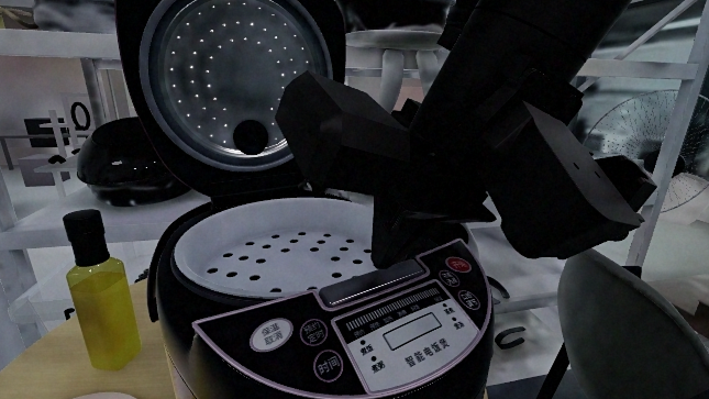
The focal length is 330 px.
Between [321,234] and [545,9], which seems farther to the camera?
[321,234]

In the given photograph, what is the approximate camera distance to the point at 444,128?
0.511 feet

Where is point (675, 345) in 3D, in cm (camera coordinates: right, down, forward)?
(48.7, 22.2, 49.5)

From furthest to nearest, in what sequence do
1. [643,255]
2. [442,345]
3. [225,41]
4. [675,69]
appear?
[643,255] > [675,69] > [225,41] > [442,345]

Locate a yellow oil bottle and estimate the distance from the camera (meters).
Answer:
(102, 308), 0.383 meters

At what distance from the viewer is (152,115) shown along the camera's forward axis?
0.372 metres

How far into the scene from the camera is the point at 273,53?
1.389 feet

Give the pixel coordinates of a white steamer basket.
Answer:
[223,235]

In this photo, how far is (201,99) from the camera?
0.401m

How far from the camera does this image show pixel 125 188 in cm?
89.0

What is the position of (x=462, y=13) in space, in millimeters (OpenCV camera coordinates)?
(297, -514, 892)

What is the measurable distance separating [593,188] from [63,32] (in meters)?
0.929

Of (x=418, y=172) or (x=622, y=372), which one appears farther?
(x=622, y=372)

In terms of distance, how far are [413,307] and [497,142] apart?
12.5cm

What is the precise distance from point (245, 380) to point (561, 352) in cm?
107.9

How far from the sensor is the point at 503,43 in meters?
0.136

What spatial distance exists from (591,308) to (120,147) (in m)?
1.171

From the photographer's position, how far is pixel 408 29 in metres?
0.759

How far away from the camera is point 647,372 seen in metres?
0.532
